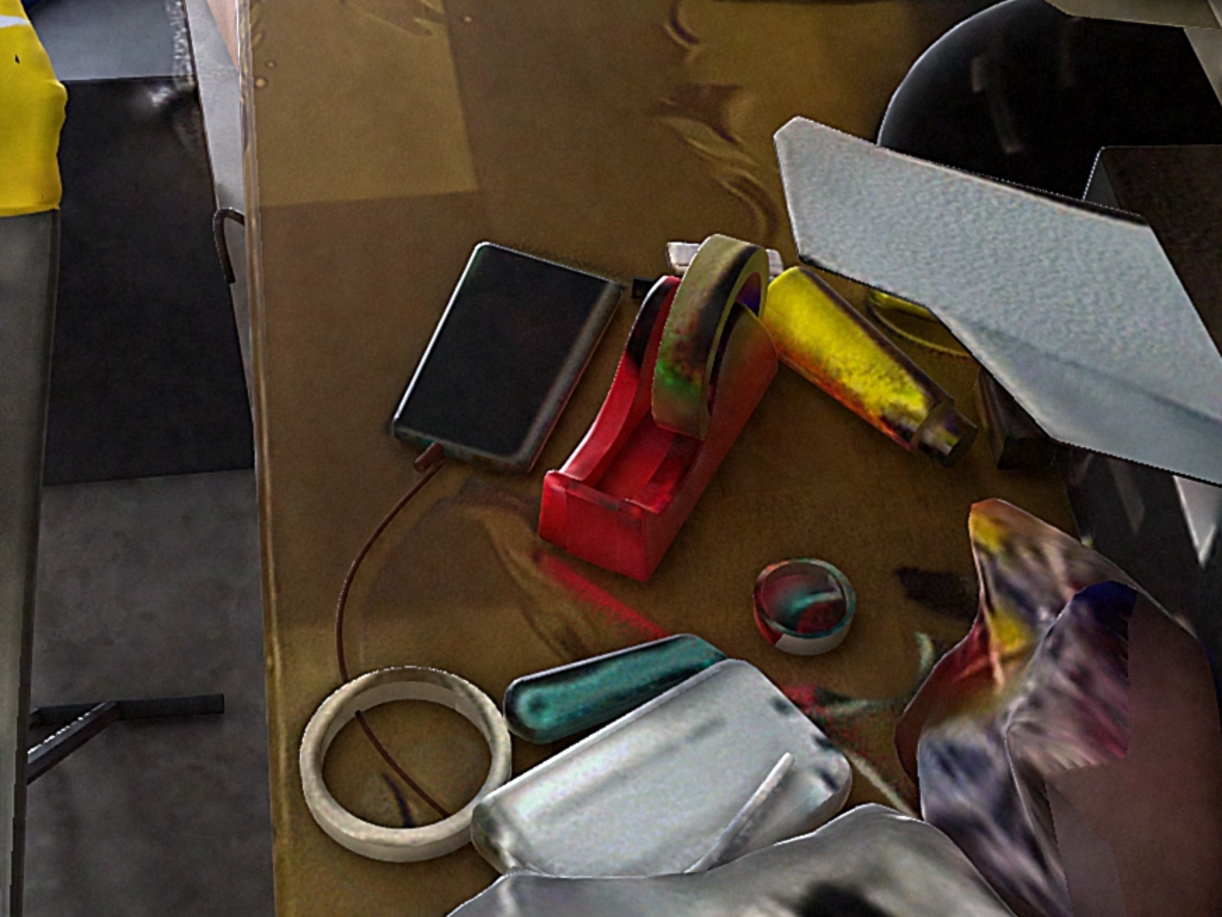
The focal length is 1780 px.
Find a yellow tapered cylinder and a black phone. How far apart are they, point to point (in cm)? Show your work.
Yellow tapered cylinder: at (816, 328), depth ≈ 89.6 cm
Black phone: at (522, 320), depth ≈ 92.2 cm
Difference in the image plane ≈ 15.1 cm
Depth difference = 92.2 − 89.6 = 2.6 cm
Distance = √(difference in the image plane² + depth difference²) = √(15.1² + 2.6²) = 15.3 cm
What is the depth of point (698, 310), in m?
0.798
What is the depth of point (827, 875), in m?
0.690
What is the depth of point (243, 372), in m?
1.865
